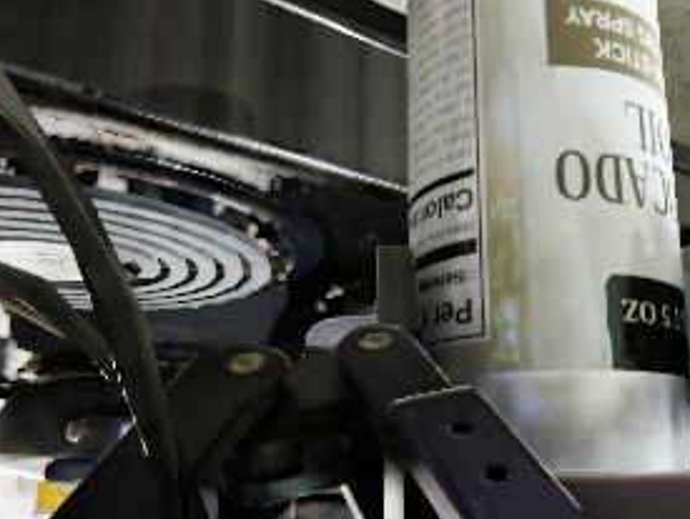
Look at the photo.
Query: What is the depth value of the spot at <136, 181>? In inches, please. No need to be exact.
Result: 15 inches
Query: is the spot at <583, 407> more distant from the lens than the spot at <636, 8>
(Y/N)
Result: N
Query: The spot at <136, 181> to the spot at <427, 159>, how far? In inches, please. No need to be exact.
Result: 10 inches
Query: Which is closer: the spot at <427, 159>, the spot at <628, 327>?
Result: the spot at <628, 327>
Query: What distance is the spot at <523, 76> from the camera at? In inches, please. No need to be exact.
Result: 6 inches
